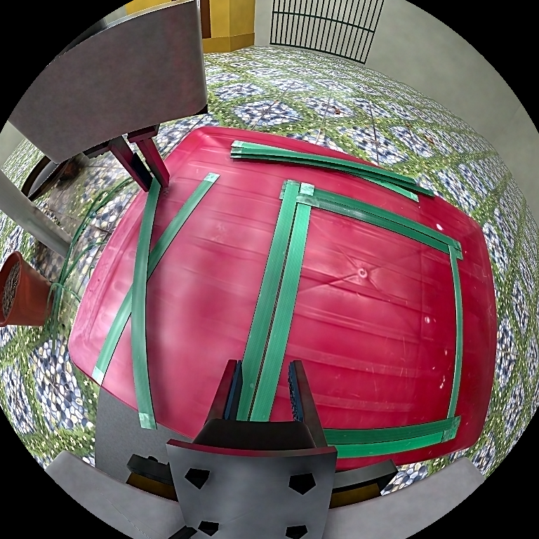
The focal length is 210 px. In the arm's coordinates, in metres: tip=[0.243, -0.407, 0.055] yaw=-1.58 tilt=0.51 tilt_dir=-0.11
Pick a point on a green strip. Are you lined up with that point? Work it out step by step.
Green strip: at (142, 280)
Going straight down, the gripper lands at: (263, 368)
Offset right in the picture ≈ -0.112 m
Offset up in the picture ≈ 0.068 m
Picture right, in the arm's axes = (cos(yaw), sin(yaw)) = (cos(-1.58), sin(-1.58)) = (-0.009, -1.000)
Picture up, in the arm's axes = (-sin(yaw), cos(yaw)) = (1.000, -0.009)
Move = offset right * picture right + offset up * picture up = -0.112 * (-0.009, -1.000) + 0.068 * (1.000, -0.009) = (0.069, 0.111) m
Target = tip + move = (0.243, -0.407) + (0.069, 0.111) = (0.312, -0.296) m
Distance to move = sqrt(0.069^2 + 0.111^2) = 0.131 m
Lined up (within 0.02 m)? 0.131 >= 0.02, so no
